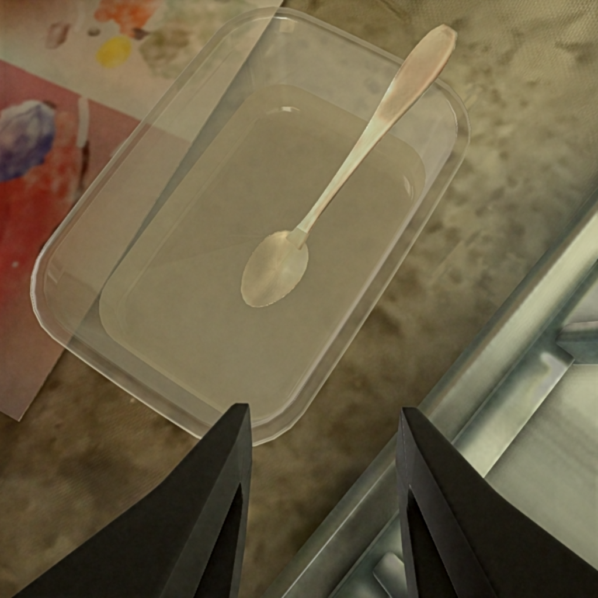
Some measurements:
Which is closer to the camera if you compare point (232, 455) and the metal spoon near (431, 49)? Point (232, 455) is closer to the camera.
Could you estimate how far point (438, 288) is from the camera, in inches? It's 9.4 inches away.
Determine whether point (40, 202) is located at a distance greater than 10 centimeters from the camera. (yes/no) yes
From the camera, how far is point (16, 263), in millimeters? Its depth is about 251 millimeters.
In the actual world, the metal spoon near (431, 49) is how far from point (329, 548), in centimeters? Around 18.0 centimeters, point to point.
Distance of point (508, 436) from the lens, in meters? Roughly 0.200 meters.
